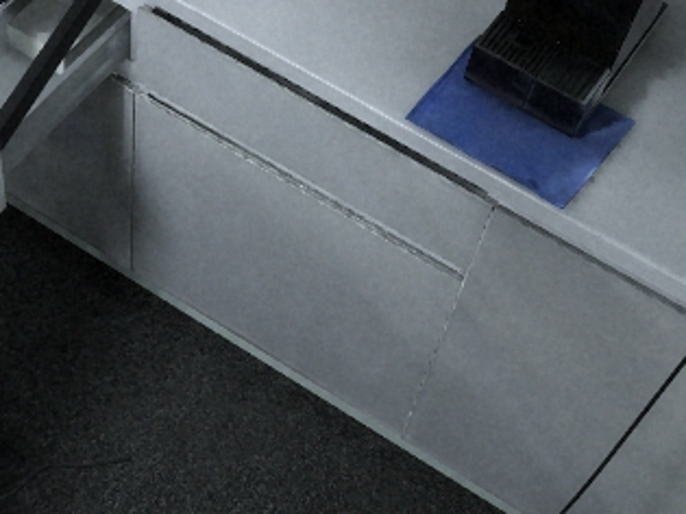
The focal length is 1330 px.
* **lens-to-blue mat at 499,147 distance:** 1.80 m
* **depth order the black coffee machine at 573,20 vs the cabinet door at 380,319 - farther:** the cabinet door
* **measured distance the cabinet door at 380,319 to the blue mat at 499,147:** 0.47 m
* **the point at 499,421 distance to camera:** 2.19 m
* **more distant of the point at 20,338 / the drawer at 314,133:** the point at 20,338
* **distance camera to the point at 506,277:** 1.92 m
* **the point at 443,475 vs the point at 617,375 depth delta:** 0.59 m
